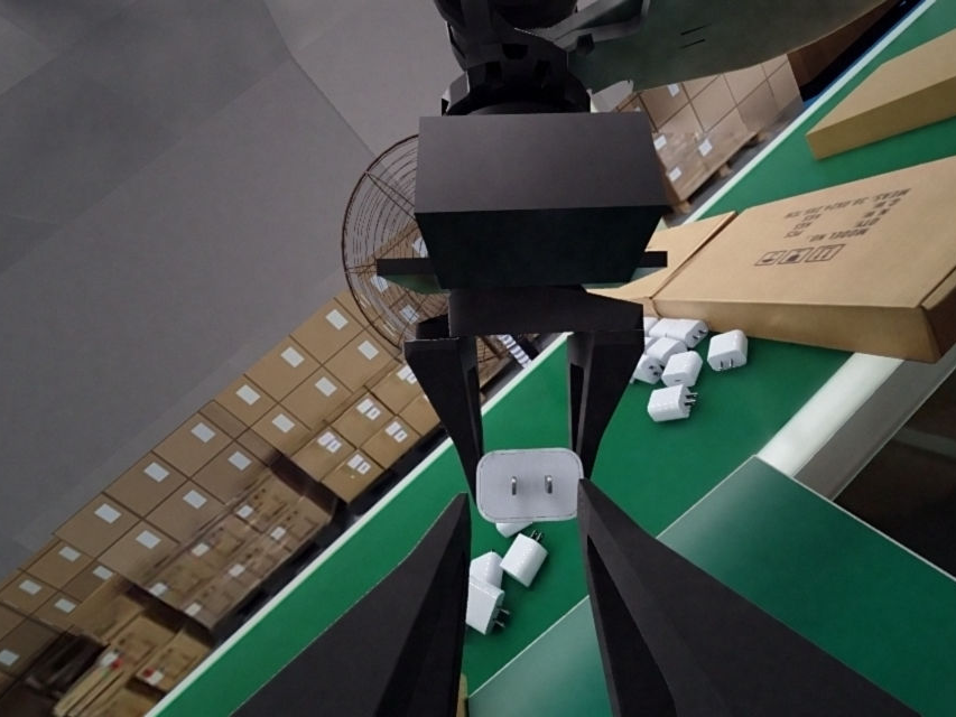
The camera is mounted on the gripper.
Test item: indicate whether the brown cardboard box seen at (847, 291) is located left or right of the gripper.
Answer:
right
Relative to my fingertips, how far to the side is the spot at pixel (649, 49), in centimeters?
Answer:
right 5.4 centimeters
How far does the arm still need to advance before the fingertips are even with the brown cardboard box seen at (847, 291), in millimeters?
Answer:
about 268 millimeters
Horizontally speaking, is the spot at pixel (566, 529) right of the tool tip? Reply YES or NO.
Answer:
YES
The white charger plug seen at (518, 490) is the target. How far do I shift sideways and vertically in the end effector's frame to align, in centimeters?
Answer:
left 0.1 centimeters / down 2.3 centimeters
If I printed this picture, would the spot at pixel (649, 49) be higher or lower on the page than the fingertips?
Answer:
higher
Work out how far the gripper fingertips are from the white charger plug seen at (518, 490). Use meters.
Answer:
about 0.039 meters
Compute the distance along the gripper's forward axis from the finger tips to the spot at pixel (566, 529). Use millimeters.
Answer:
about 260 millimeters
